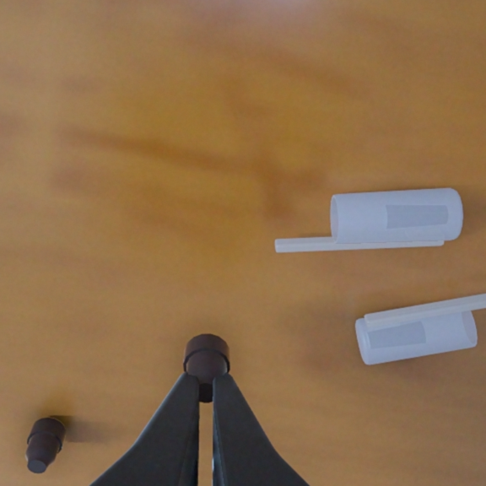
- the translucent pen cap near (413,207) side relative to gripper (left/right): Right
- fingertip approach offset of the translucent pen cap near (413,207): 1.7 cm
- the translucent pen cap near (413,207) offset above or below gripper aim (wrist camera): 3.4 cm up
